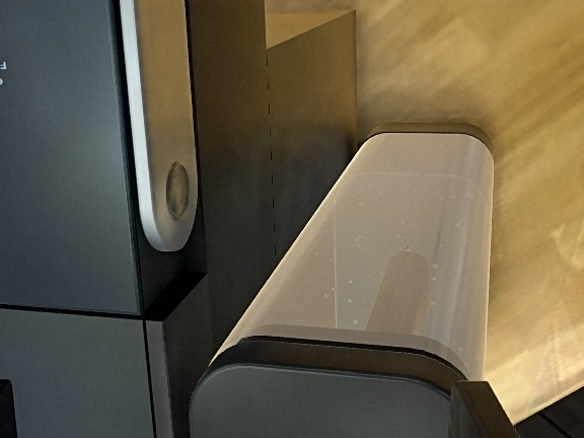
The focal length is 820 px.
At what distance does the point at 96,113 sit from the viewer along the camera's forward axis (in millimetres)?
201

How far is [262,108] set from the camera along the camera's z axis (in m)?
0.30

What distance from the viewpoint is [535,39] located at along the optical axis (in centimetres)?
46.4

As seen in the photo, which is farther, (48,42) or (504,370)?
(504,370)

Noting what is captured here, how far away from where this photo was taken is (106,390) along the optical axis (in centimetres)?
22.6

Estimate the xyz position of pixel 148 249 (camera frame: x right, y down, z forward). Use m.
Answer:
(-0.038, 0.008, 0.218)

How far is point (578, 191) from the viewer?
484mm

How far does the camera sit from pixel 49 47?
19.9cm

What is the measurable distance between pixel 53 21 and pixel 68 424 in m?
0.11

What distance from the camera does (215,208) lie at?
25.2cm

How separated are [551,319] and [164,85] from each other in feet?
1.22

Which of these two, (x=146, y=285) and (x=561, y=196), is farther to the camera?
(x=561, y=196)

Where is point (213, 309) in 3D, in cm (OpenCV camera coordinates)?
(-2.4, 2.8, 25.4)

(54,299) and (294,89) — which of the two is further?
(294,89)

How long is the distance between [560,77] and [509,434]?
1.194 ft

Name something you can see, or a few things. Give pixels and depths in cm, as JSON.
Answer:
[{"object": "water tank", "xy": [376, 283], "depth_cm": 25.8}]

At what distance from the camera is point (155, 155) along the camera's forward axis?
20.6 cm

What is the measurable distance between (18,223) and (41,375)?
45 millimetres
